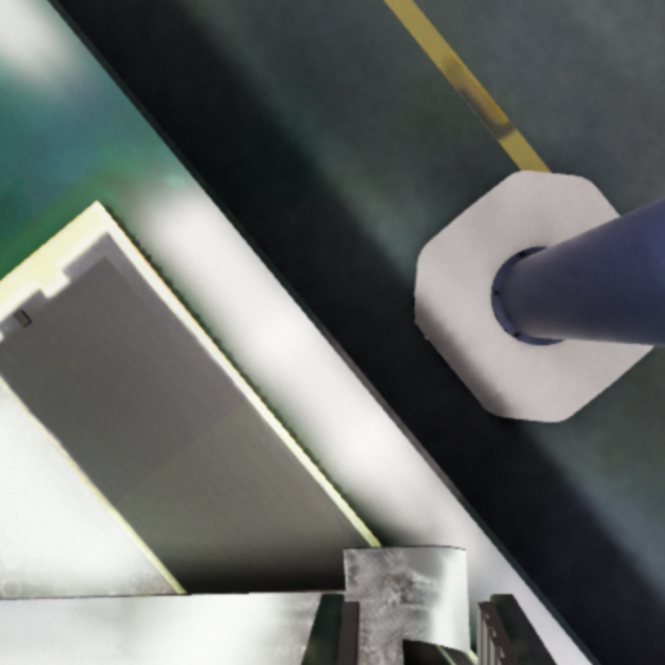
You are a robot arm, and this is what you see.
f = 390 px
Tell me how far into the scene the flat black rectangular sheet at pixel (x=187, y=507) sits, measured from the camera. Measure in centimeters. 14.4 cm
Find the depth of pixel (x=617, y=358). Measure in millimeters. 797 mm
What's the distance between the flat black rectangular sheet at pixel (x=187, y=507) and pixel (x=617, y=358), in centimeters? 93.6 cm
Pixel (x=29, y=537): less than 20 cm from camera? Yes
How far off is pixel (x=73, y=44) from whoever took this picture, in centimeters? 14.9 cm
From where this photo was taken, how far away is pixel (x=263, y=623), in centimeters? 12.7 cm
